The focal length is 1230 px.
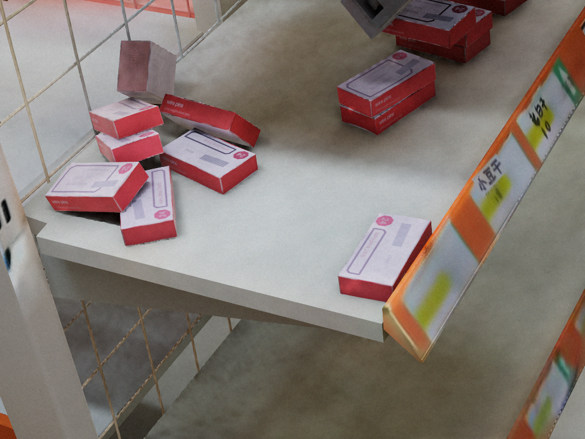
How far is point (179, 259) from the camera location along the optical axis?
797 mm

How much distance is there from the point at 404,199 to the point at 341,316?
0.12 meters

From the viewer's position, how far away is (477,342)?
1.13m

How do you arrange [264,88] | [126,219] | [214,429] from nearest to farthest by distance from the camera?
[126,219]
[264,88]
[214,429]

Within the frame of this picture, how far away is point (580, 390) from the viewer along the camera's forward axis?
1.46 metres

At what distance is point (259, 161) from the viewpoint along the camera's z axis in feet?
2.88

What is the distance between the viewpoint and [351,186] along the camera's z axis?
0.84 metres

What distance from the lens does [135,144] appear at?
85.5 cm

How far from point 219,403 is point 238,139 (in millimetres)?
313

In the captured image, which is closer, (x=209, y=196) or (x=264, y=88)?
(x=209, y=196)

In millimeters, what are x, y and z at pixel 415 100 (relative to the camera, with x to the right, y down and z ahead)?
(90, -87, 901)

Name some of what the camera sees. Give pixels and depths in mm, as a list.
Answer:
- wire grid (28,108): 860 mm

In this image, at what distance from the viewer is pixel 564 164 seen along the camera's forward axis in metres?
1.33

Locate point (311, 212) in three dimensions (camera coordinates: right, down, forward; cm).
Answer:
(1.3, -0.5, 81.9)

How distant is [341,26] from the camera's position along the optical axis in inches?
40.56

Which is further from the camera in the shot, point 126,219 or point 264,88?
point 264,88

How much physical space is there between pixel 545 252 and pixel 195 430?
1.301ft

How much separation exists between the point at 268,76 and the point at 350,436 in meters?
0.32
